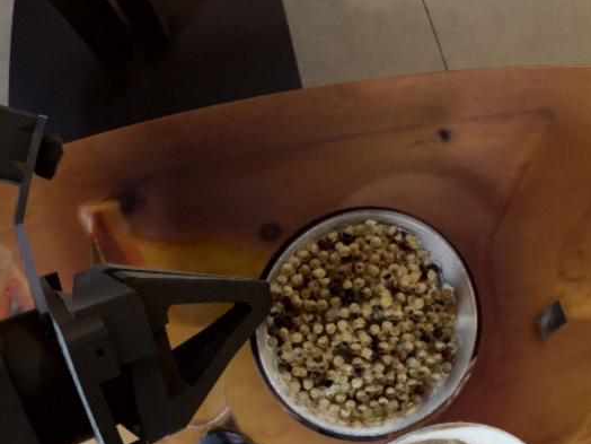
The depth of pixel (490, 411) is twenty-five centimetres.
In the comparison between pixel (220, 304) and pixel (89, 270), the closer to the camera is pixel (89, 270).
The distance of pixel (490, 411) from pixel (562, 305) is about nine centimetres.
